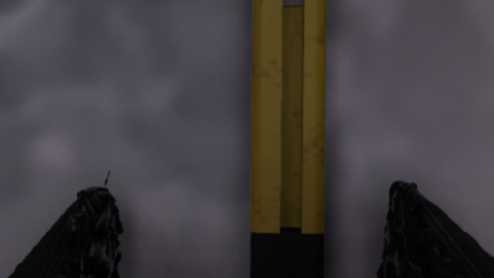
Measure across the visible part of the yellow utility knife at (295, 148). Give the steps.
Real size ≈ 1.4 cm
Opposite edges: (250, 148), (325, 148)
Size in pixels = 325 − 250 = 75 px
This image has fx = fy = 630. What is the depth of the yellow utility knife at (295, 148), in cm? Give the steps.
Depth = focal length × real size ÷ size in pixels = 630 × 1.4 ÷ 75 = 11.8 cm
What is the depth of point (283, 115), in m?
0.118
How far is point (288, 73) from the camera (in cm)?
11.8
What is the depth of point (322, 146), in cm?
11.5
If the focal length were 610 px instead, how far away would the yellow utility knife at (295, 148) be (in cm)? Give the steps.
Depth = focal length × real size ÷ size in pixels = 610 × 1.4 ÷ 75 = 11.4 cm
